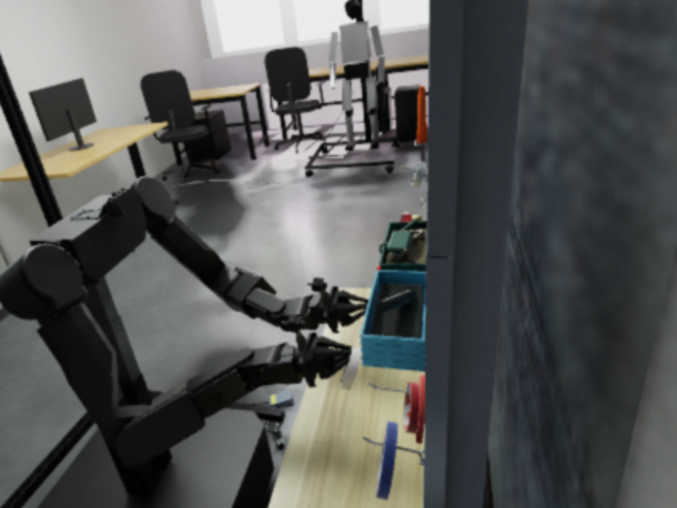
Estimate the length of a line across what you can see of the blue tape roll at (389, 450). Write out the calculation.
Physical size ≈ 10.8 cm
Edge pixels: (381, 498), (394, 422)
Apparent size = √((394 - 381)² + (498 - 422)²) = 77 px
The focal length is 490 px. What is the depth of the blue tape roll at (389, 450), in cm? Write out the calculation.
Depth = focal length × physical size / apparent size = 490 × 10.8 / 77 = 68.7 cm
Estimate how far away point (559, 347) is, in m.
0.620
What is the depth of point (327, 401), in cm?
116.6
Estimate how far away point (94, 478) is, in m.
1.566
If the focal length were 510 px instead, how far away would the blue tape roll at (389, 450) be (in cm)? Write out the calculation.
Depth = focal length × physical size / apparent size = 510 × 10.8 / 77 = 71.5 cm
